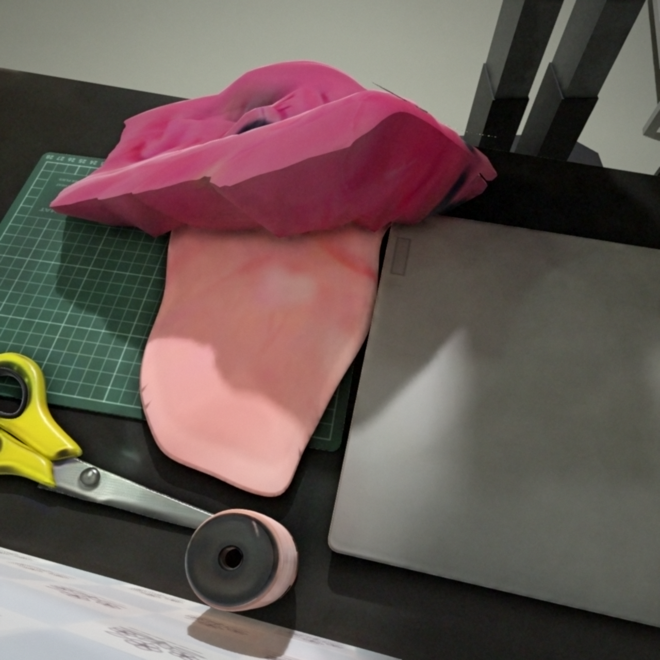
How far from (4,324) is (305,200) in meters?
0.238

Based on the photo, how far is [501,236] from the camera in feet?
1.254

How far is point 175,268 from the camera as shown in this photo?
37.3 centimetres

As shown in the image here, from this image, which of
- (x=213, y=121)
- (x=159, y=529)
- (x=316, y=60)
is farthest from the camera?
(x=316, y=60)

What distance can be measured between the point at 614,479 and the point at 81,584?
28.3 cm

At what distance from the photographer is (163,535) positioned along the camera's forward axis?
0.302 m

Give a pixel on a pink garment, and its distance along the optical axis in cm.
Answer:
(307, 122), 27.7 cm

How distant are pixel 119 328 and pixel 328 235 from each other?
0.535ft

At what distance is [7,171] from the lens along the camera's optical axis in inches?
17.57

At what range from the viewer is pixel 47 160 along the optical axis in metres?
0.449

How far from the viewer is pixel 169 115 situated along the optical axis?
1.500 feet

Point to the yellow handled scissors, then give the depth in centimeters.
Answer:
(55,456), 31.3 centimeters

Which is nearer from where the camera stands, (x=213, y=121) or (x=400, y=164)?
(x=400, y=164)

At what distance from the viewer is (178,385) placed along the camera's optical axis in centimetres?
32.0

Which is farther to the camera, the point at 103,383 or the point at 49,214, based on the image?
the point at 49,214

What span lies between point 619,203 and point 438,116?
1275 millimetres

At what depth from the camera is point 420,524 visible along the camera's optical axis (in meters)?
0.285

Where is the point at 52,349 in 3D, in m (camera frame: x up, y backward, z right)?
(-0.013, -0.359, -0.193)

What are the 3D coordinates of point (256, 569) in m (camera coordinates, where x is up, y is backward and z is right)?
(-0.083, -0.180, -0.026)
